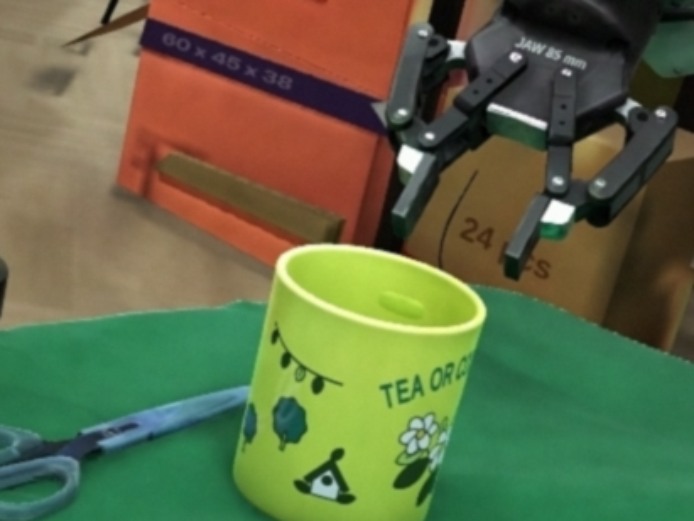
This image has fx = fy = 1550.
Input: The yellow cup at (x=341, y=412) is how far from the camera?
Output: 591 mm.
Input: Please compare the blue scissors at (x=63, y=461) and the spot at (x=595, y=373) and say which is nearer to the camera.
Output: The blue scissors at (x=63, y=461).
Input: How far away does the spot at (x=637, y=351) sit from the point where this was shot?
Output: 877 mm.
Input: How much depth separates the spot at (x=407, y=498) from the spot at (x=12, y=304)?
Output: 1936 mm.
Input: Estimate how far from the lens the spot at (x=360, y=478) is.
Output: 600 mm.
